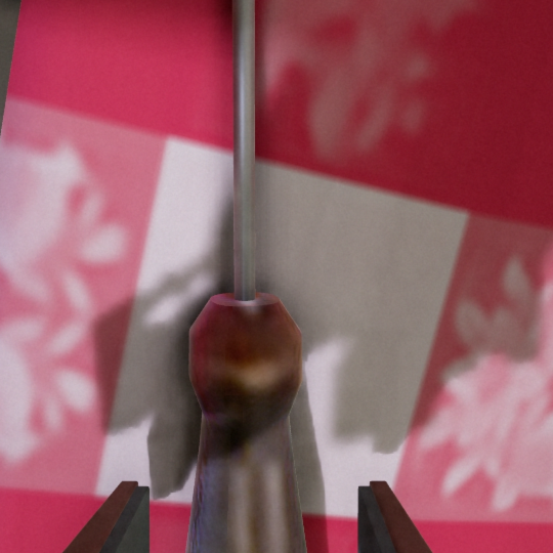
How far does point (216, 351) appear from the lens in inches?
5.87

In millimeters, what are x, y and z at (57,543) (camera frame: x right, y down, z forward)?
(-60, 73, 176)

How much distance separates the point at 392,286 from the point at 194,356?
63 mm

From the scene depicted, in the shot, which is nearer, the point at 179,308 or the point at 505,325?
the point at 179,308

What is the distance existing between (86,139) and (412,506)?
14.7cm

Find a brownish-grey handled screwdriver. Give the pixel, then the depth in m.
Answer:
[243, 428], 0.155 m

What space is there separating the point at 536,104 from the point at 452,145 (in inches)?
1.12

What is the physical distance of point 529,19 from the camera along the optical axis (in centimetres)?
17.6

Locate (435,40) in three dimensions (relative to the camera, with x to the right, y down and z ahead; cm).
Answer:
(4.3, -6.4, 17.1)

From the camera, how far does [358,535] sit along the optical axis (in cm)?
15.8

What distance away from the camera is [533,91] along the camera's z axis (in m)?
0.181

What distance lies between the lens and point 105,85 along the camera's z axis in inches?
6.00

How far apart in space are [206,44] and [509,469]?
16.1 centimetres

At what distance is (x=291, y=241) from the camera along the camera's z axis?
0.568ft

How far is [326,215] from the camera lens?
0.174 m

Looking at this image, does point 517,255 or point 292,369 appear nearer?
point 292,369

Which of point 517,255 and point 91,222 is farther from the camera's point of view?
point 517,255

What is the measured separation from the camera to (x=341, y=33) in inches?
6.45
